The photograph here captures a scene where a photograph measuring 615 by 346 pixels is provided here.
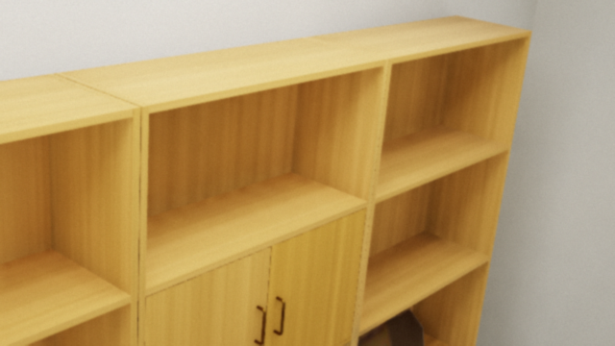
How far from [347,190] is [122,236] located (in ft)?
2.773

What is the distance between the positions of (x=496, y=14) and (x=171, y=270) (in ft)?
6.472

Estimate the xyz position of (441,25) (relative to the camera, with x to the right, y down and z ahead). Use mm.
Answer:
(451, -497, 2801)

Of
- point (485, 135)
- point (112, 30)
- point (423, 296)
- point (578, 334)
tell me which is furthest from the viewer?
point (578, 334)

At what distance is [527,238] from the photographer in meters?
3.833

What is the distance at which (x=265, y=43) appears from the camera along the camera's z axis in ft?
7.492

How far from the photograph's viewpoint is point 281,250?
2.119 metres

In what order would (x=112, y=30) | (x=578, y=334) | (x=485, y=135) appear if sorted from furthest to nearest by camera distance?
(x=578, y=334)
(x=485, y=135)
(x=112, y=30)

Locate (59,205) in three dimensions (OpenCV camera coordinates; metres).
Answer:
(-0.558, 0.072, 1.869)

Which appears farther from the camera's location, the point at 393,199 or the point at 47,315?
the point at 393,199

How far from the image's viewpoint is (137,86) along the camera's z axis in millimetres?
1761

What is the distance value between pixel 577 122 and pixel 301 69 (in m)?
1.919

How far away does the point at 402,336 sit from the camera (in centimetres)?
322.1

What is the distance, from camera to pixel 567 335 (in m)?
3.804

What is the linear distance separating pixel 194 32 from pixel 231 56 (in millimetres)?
113

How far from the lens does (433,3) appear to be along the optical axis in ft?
9.628

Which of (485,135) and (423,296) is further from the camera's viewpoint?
(485,135)

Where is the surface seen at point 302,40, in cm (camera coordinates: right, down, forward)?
(-1.5, -37.5, 236.2)

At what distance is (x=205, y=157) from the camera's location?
223.6cm

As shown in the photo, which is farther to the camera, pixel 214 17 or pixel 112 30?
pixel 214 17

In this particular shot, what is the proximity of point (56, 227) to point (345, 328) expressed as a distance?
0.961m

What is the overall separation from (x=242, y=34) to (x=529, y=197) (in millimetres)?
1995

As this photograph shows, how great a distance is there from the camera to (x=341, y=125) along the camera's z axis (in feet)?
7.777
